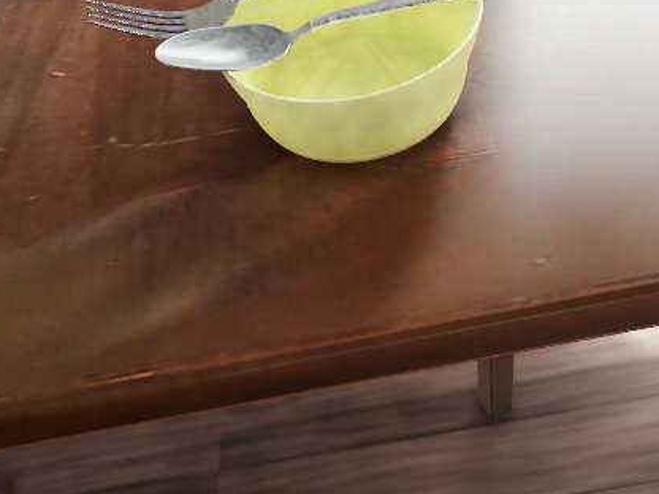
Relative to the camera, the silver spoon at x=265, y=40 sits at a depth of 30.8 centimetres.
The camera depth at the silver fork at x=225, y=10 is 32.0 centimetres.
The spot at pixel x=13, y=203 has a depth from the camera of 34.2 centimetres.
Given the spot at pixel x=106, y=113 and the spot at pixel x=306, y=364, the farther one from the lens is the spot at pixel x=106, y=113.
